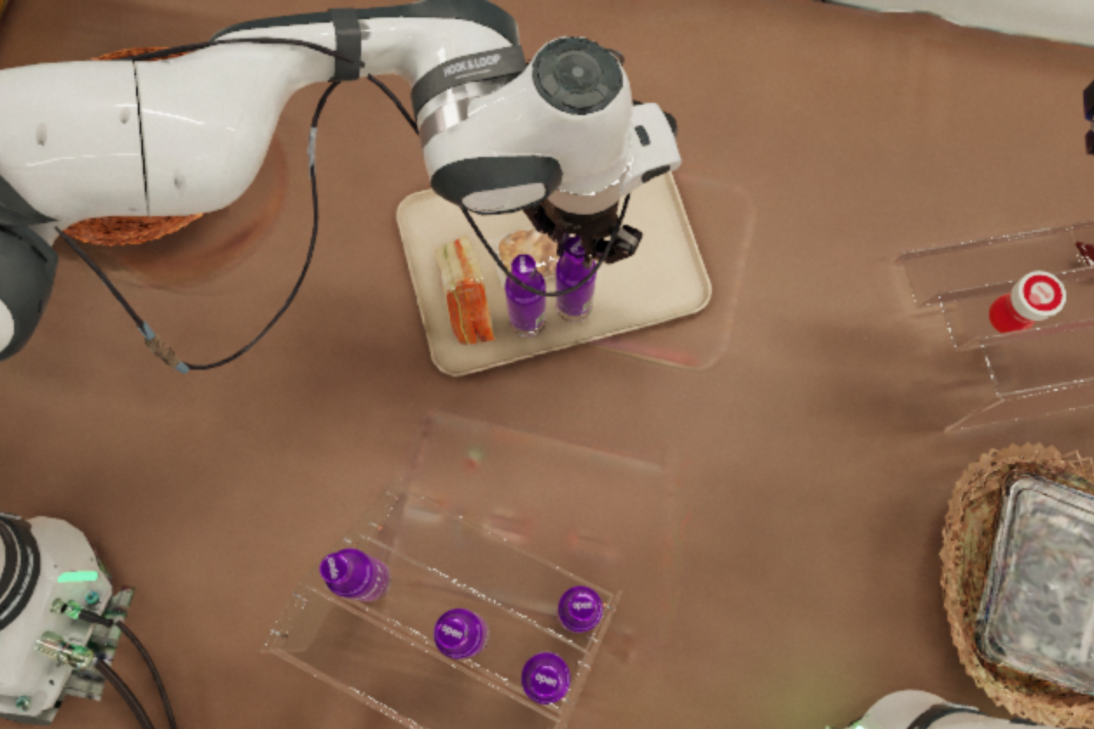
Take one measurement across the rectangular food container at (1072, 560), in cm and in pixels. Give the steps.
Real span ≈ 22.0 cm
Edge pixels: (1046, 680), (1087, 493)
Span in pixels = √((1087 - 1046)² + (680 - 493)²) = 191 px
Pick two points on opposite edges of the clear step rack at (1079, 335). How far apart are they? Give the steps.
Real span ≈ 24.8 cm
Edge pixels: (1027, 232), (1060, 413)
Span in pixels = √((1060 - 1027)² + (413 - 232)²) = 184 px
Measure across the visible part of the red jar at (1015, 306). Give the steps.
Real span ≈ 9.0 cm
Edge pixels: (991, 320), (1062, 282)
Span in pixels = √((1062 - 991)² + (320 - 282)²) = 81 px
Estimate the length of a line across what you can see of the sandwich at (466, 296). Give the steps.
Real span ≈ 14.4 cm
Edge pixels: (451, 241), (479, 343)
Span in pixels = √((479 - 451)² + (343 - 241)²) = 106 px
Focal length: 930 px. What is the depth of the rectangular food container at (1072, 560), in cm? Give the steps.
Distance = focal length × real span / span in pixels = 930 × 22.0 / 191 = 107.1 cm
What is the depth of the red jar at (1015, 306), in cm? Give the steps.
Distance = focal length × real span / span in pixels = 930 × 9.0 / 81 = 103.3 cm
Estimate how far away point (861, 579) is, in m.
1.141
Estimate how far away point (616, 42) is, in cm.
134.8
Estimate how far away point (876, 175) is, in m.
1.292
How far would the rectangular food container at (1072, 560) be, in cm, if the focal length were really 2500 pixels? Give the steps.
Distance = focal length × real span / span in pixels = 2500 × 22.0 / 191 = 288.0 cm
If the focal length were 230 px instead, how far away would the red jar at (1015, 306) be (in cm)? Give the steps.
Distance = focal length × real span / span in pixels = 230 × 9.0 / 81 = 25.6 cm
